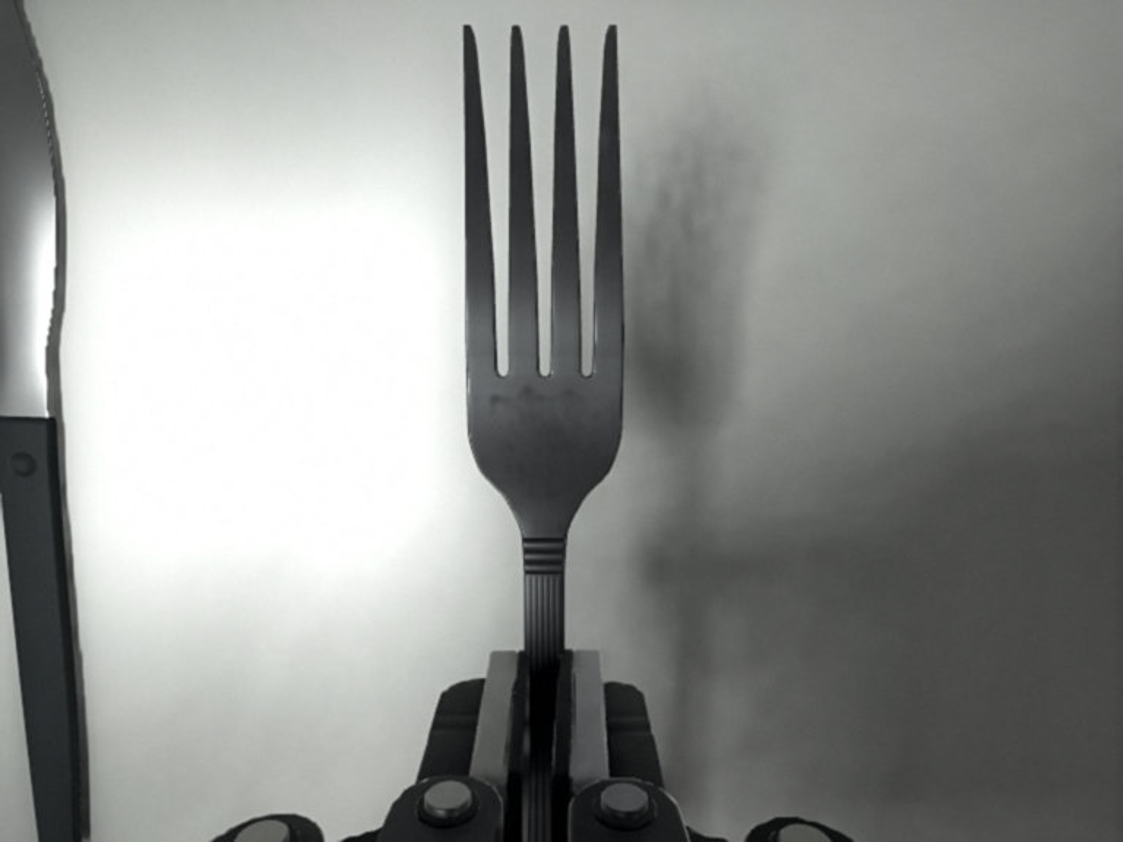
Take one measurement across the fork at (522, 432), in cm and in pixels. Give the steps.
Real span ≈ 2.5 cm
Endpoints: (468, 433), (621, 432)
Span in the image = sqrt((621 - 468)^2 + (433 - 432)^2) = 153 px
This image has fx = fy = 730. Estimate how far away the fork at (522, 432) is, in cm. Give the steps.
Distance from the camera = focal length * real span / span in the image = 730 * 2.5 / 153 = 11.9 cm
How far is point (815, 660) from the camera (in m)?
0.178
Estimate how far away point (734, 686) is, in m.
0.180
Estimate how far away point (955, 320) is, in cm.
16.4
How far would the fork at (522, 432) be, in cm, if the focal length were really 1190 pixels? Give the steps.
Distance from the camera = focal length * real span / span in the image = 1190 * 2.5 / 153 = 19.4 cm
